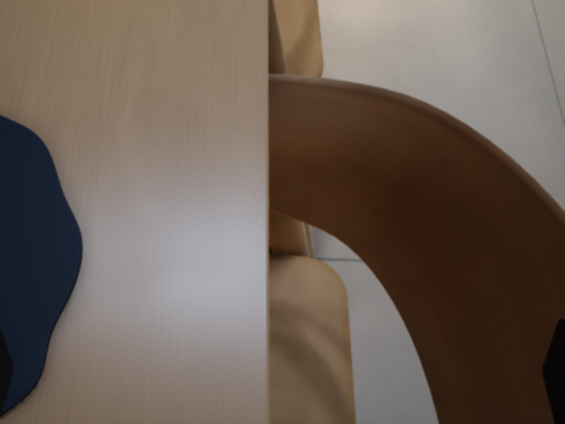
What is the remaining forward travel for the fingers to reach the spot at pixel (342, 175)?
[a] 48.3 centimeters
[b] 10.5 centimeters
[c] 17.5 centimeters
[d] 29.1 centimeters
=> [d] 29.1 centimeters
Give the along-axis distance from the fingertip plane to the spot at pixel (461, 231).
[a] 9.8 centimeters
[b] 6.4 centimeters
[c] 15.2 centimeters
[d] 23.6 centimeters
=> [d] 23.6 centimeters
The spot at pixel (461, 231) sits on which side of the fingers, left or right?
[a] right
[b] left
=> [a] right
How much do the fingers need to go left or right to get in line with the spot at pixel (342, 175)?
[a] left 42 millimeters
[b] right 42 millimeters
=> [b] right 42 millimeters
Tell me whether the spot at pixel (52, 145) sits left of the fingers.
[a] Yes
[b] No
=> [a] Yes
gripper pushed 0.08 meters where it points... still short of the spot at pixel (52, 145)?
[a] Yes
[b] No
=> [a] Yes
